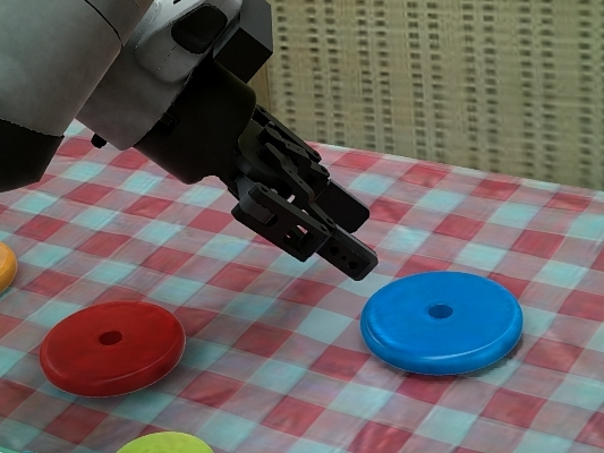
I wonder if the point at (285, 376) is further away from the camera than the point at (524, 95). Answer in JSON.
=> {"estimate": false}
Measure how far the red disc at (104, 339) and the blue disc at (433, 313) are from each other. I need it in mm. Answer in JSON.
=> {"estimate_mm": 223}
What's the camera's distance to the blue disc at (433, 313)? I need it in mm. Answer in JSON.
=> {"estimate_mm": 900}
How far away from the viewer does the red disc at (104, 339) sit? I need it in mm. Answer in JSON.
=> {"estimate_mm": 906}
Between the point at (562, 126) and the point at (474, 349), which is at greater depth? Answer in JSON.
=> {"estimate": "point at (562, 126)"}
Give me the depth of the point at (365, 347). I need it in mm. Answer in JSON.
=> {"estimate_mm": 893}
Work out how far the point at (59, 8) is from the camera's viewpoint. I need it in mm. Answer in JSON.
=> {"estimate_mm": 676}
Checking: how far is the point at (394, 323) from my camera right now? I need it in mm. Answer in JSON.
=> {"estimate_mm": 884}
